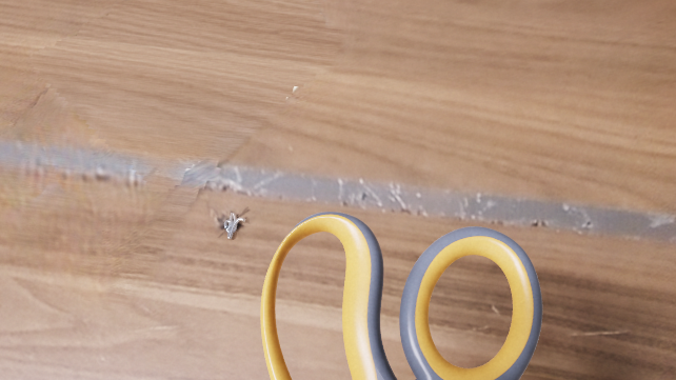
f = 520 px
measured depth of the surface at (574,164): 32 cm.
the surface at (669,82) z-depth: 34 cm.
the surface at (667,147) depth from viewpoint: 32 cm.
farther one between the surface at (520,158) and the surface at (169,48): The surface at (169,48).
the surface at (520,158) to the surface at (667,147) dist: 9 cm.
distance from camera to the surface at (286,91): 36 cm.
